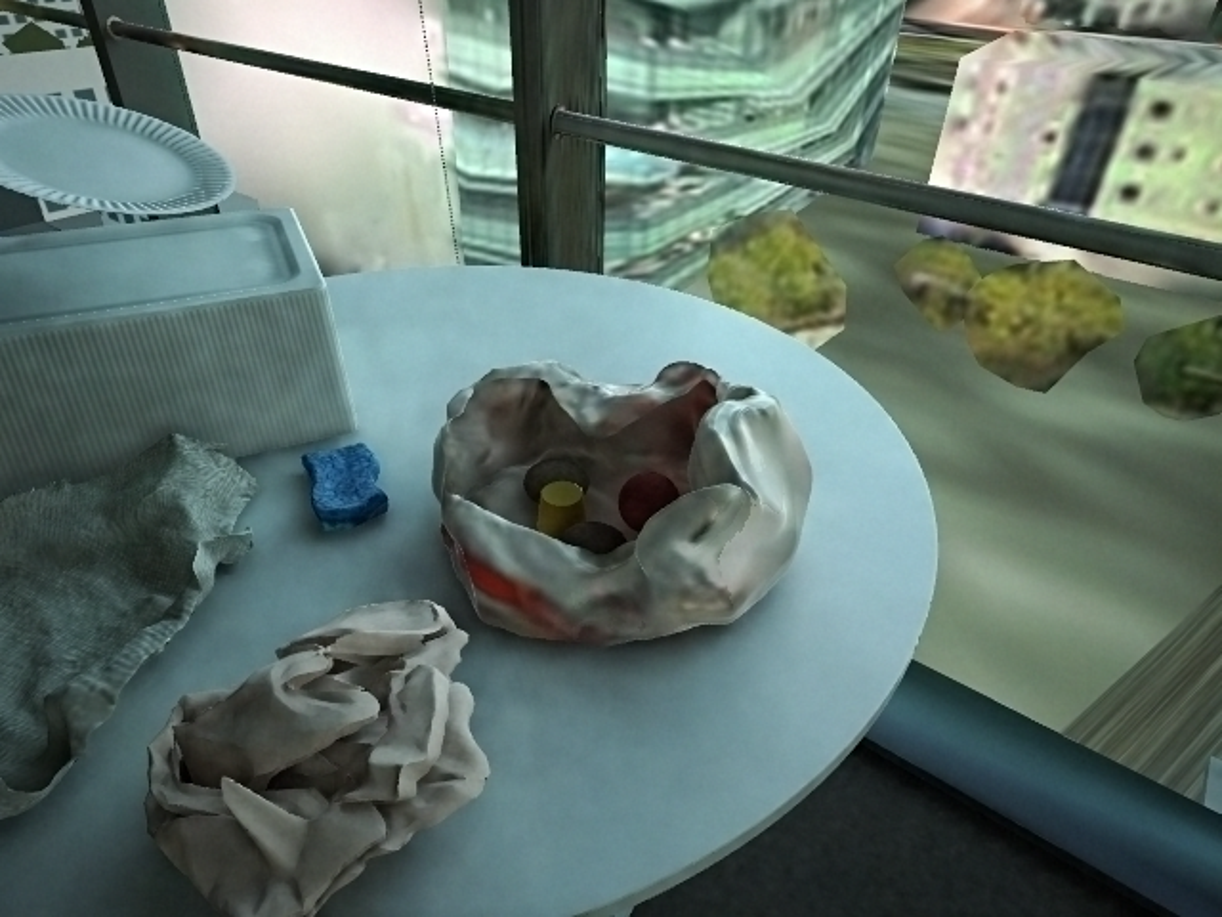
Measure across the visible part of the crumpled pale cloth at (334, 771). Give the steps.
Physical span ≈ 13.3 cm
Opposite edges: (259, 668), (392, 851)
Span in pixels = √((392 - 259)² + (851 - 668)²) = 226 px
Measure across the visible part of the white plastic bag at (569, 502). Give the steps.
Physical span ≈ 29.9 cm
Opposite edges: (439, 501), (807, 506)
Span in pixels = √((807 - 439)² + (506 - 501)²) = 368 px
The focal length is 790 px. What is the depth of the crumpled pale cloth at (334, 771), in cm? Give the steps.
Depth = focal length × physical span / span in pixels = 790 × 13.3 / 226 = 46.5 cm
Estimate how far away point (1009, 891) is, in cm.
121.6
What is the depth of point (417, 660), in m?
0.529
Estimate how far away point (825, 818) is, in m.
1.305
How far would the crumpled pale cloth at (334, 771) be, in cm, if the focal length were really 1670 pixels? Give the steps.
Depth = focal length × physical span / span in pixels = 1670 × 13.3 / 226 = 98.3 cm
